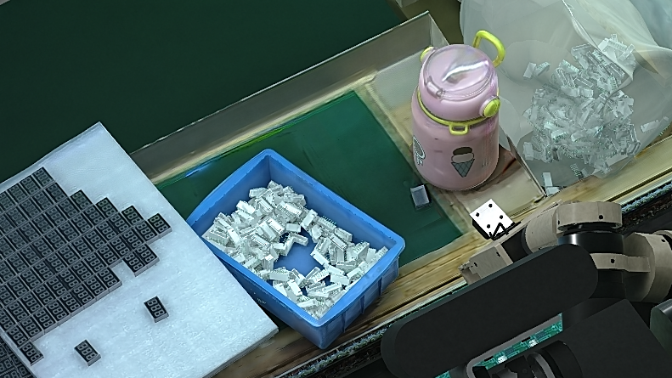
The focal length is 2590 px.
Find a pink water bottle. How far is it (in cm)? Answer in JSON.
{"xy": [434, 149], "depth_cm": 263.3}
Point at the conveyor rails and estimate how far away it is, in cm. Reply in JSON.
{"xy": [633, 188], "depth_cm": 269.4}
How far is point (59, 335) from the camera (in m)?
2.526
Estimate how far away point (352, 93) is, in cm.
276.9
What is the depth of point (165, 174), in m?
2.720
